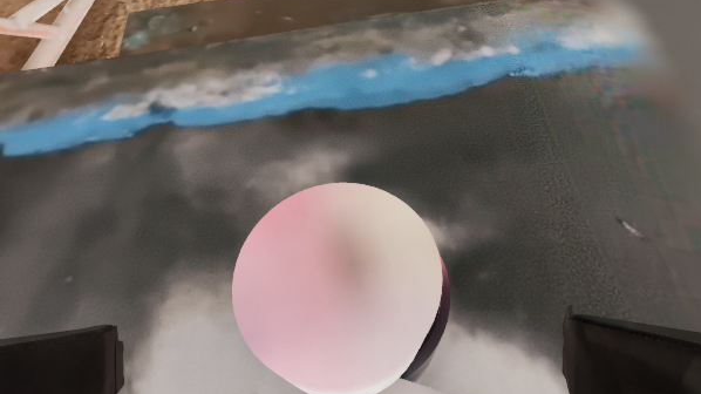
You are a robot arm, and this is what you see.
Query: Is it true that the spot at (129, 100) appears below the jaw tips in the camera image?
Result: no
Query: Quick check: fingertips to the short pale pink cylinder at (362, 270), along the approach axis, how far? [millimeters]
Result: 26
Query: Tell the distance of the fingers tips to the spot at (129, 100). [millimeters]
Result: 204
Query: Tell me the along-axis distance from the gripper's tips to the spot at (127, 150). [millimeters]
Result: 129
